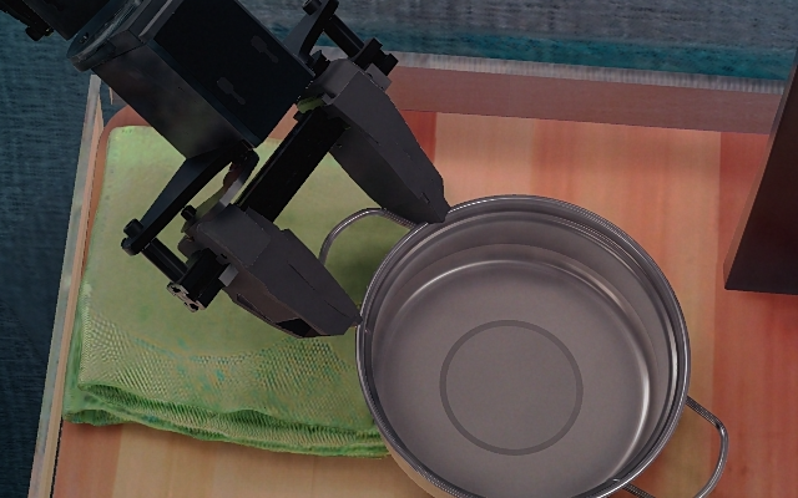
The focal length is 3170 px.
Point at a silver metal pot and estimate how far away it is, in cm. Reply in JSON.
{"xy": [528, 333], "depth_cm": 95.2}
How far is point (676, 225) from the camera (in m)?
0.994
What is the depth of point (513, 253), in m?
0.959
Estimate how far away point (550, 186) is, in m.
1.001
